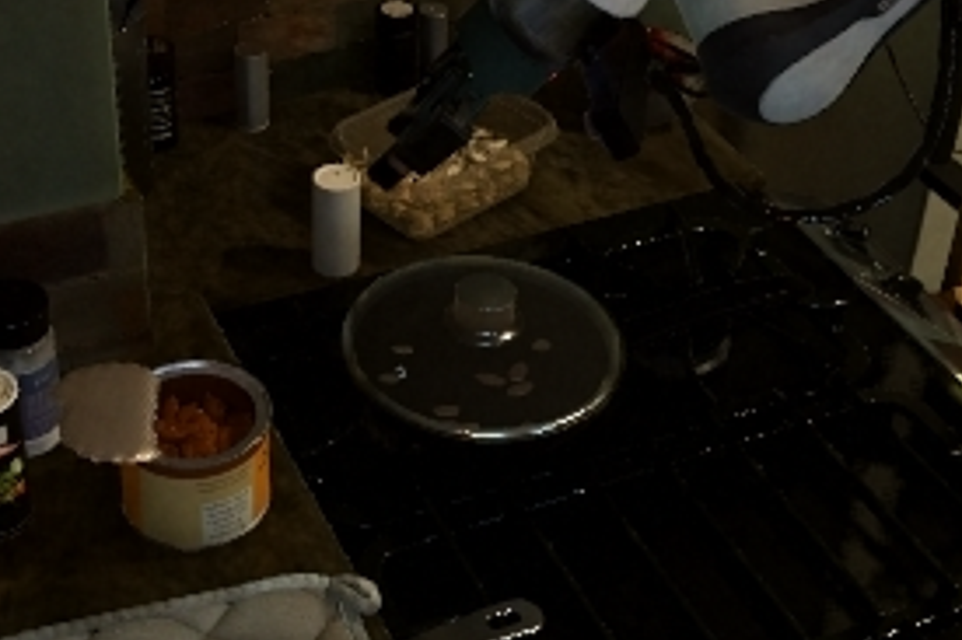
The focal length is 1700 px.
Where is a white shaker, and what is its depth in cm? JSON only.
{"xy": [334, 215], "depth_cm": 138.5}
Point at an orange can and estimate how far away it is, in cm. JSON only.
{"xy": [208, 515], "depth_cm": 92.5}
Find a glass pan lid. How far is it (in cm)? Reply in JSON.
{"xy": [435, 368], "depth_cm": 115.5}
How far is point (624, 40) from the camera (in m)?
1.179
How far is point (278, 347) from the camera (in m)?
1.343
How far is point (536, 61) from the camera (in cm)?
113.1
